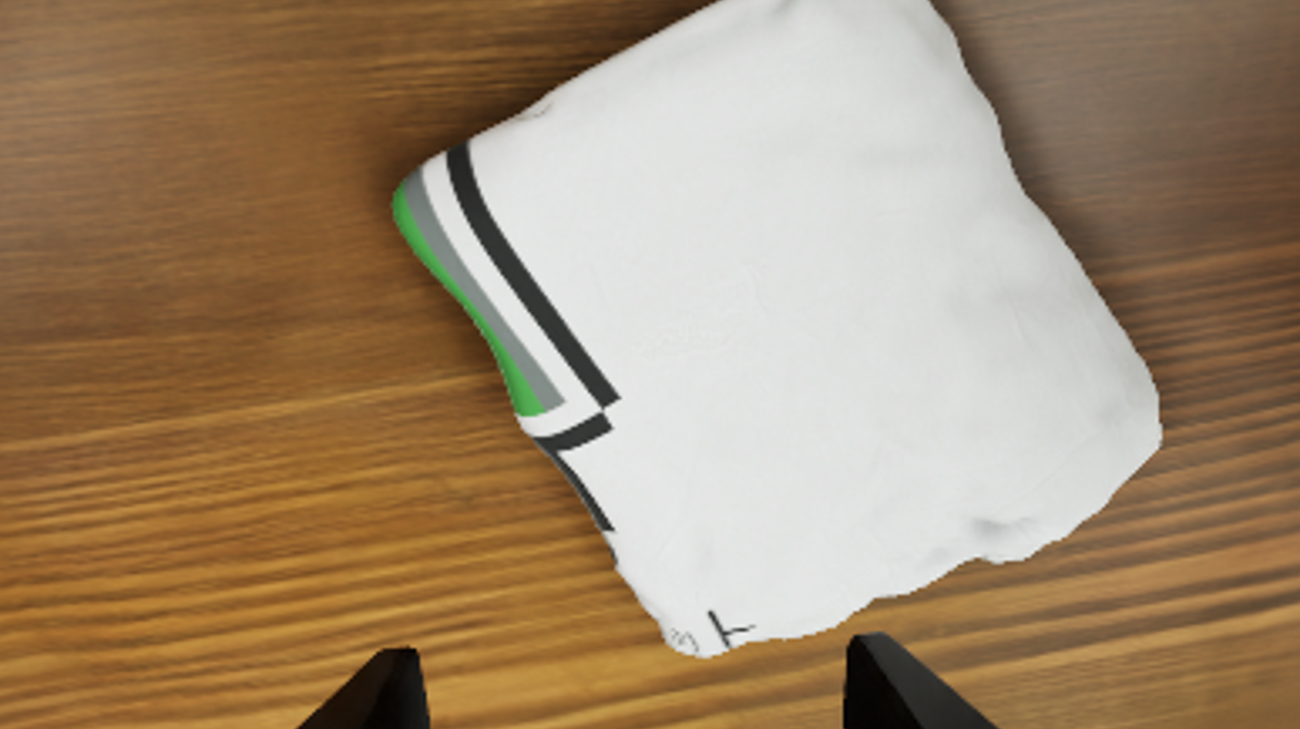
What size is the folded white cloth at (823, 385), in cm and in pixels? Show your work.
Physical size: about 17.4 cm
Edge pixels: (628, 49), (936, 579)
Apparent size = sqrt((936 - 628)^2 + (579 - 49)^2) = 613 px
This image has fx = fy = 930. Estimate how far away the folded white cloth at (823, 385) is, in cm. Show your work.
Depth = focal length * physical size / apparent size = 930 * 17.4 / 613 = 26.4 cm
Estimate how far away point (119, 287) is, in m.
0.254
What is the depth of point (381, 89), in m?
0.243
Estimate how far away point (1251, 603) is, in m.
0.340
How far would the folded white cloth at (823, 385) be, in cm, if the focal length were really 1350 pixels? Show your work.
Depth = focal length * physical size / apparent size = 1350 * 17.4 / 613 = 38.3 cm
